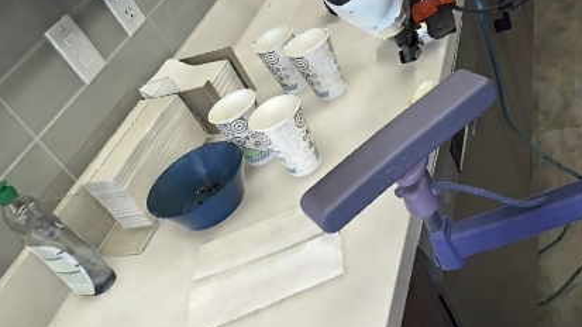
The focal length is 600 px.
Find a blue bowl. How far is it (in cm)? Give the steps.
Pixel: (224, 162)
Edge pixels: (151, 214), (243, 168)
Apparent span = √((243 − 151)² + (214 − 168)²) = 103 px
Physical span ≈ 16.6 cm
Depth = focal length × physical span / apparent span = 600 × 16.6 / 103 = 96.7 cm
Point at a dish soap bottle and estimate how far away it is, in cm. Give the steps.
Pixel: (76, 261)
Edge pixels: (9, 200), (106, 290)
Apparent span = √((106 − 9)² + (290 − 200)²) = 132 px
Physical span ≈ 20.1 cm
Depth = focal length × physical span / apparent span = 600 × 20.1 / 132 = 91.4 cm
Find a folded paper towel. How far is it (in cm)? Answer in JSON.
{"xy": [307, 251], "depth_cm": 83.4}
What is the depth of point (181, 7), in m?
1.37
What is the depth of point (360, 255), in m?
0.79
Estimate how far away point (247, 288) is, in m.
0.83
